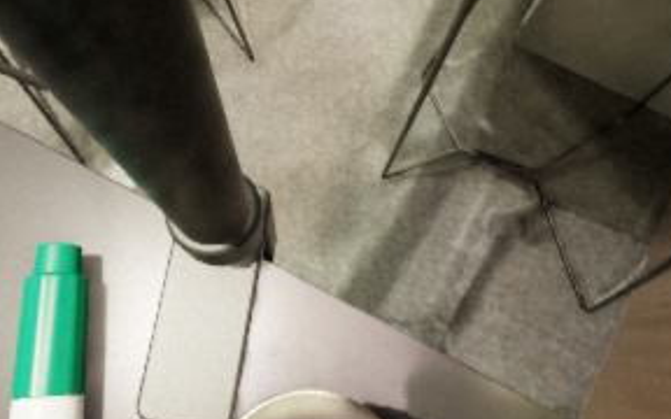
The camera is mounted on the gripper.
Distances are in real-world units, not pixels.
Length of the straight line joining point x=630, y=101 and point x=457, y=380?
~122.0 cm

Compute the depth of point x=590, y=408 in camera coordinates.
Approximately 94.4 cm.

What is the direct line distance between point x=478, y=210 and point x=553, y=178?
Close to 18.2 cm.

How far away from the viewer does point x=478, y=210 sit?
Somewhere near 106.1 cm.

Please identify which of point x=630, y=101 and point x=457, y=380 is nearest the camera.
Point x=457, y=380 sits closer.

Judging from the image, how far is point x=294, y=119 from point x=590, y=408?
82.3 cm

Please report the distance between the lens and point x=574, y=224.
106.7 cm.

